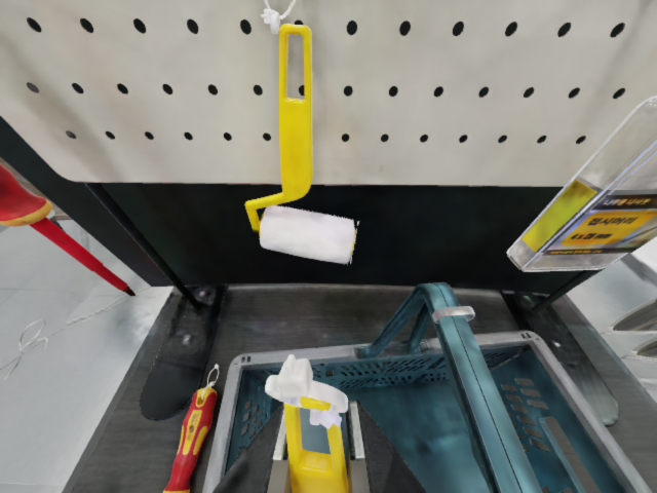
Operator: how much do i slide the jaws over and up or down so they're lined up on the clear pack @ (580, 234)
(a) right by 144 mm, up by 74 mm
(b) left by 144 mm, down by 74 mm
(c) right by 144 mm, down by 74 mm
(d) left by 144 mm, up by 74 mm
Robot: a
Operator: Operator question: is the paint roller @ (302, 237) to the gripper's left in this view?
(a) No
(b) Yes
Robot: b
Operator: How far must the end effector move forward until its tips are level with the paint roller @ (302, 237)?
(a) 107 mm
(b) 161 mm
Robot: a
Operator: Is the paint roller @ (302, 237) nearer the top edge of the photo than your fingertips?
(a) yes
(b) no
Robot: a
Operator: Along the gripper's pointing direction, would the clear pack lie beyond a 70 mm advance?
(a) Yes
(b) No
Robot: b
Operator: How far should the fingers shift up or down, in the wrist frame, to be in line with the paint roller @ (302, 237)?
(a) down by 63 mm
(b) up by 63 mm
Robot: b
